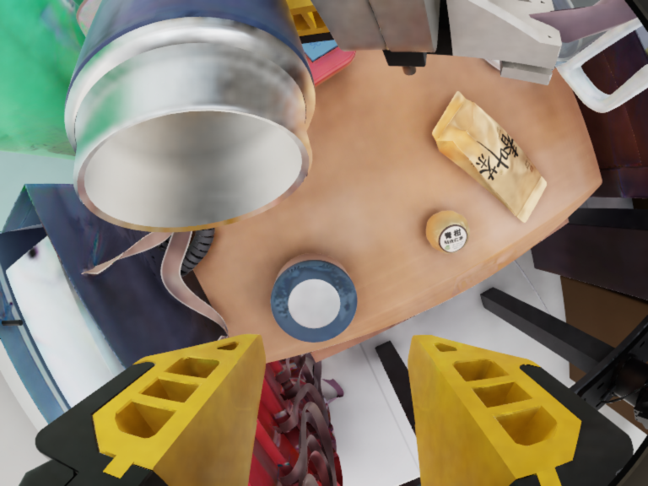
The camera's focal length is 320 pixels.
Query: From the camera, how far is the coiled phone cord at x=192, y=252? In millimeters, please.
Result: approx. 238 mm
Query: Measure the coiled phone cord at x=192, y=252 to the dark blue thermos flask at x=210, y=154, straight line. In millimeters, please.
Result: approx. 157 mm
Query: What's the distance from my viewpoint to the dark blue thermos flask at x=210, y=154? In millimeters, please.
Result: approx. 101 mm
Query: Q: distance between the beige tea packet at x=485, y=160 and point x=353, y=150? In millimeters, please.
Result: approx. 113 mm
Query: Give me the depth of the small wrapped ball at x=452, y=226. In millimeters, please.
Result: approx. 229 mm
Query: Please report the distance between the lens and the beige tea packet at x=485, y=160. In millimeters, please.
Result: approx. 235 mm
